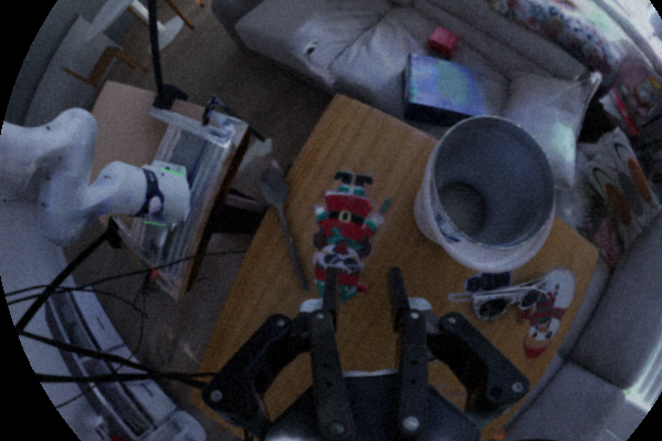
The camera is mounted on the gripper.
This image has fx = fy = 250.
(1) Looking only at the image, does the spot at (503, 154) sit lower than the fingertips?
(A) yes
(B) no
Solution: B
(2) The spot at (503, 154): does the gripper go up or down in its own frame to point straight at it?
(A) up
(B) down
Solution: A
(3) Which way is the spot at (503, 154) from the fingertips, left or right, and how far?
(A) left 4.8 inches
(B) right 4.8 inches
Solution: B
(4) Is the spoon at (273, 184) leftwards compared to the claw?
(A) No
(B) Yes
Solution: B
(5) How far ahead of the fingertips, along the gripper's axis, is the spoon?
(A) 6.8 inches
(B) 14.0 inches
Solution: A
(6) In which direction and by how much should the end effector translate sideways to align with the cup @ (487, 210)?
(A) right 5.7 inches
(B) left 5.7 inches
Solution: A
